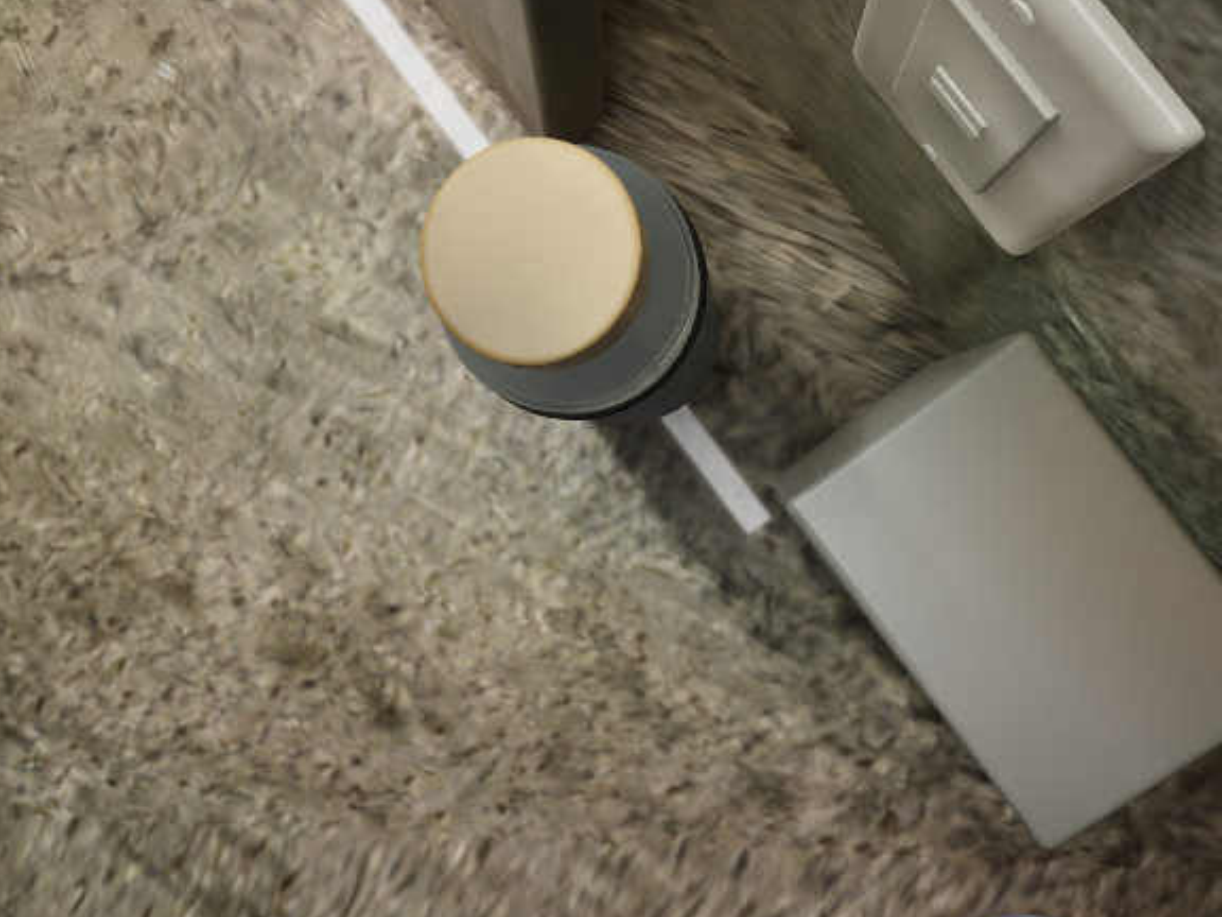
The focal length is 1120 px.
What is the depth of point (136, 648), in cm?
50.4
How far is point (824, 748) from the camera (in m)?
0.45
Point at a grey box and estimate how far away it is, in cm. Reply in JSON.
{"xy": [926, 499], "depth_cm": 29.5}
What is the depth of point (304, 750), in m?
0.49
